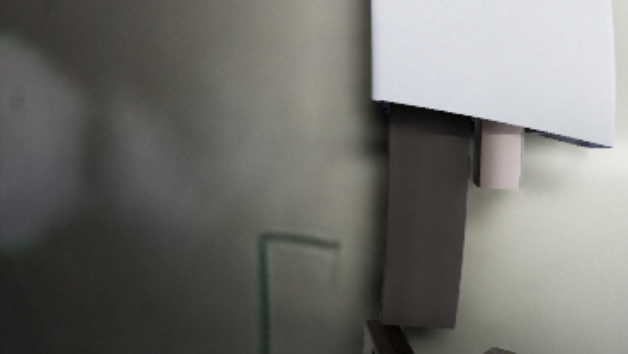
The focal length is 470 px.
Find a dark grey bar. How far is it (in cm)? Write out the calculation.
Position in the image: (429, 300)
Edges: (386, 214), (466, 217)
Size in pixels = sqrt((466 - 386)^2 + (217 - 214)^2) = 80 px
Physical size ≈ 2.5 cm
Distance = focal length * physical size / size in pixels = 470 * 2.5 / 80 = 14.7 cm
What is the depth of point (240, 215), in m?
0.179
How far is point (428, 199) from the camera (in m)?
0.142
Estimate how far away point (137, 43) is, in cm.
18.1
